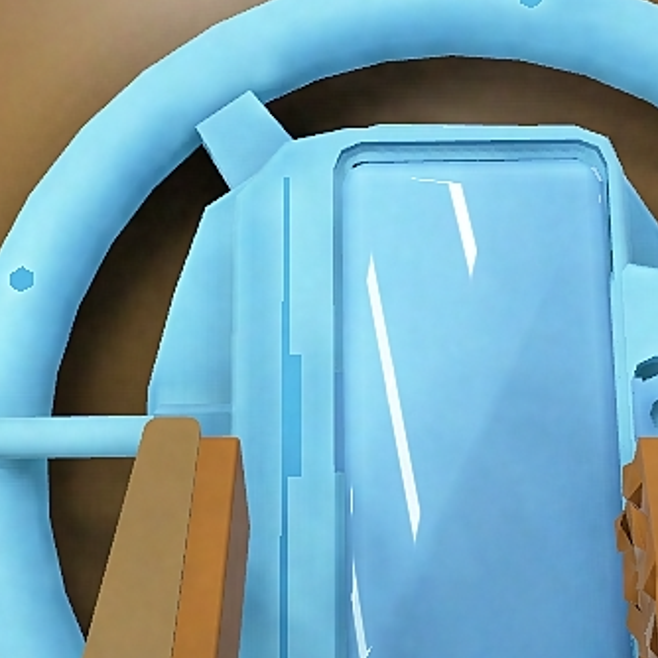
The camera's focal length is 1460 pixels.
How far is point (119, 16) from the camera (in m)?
0.173
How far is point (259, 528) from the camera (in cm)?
12.9
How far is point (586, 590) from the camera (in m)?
0.127
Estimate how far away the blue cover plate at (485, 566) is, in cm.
13.4
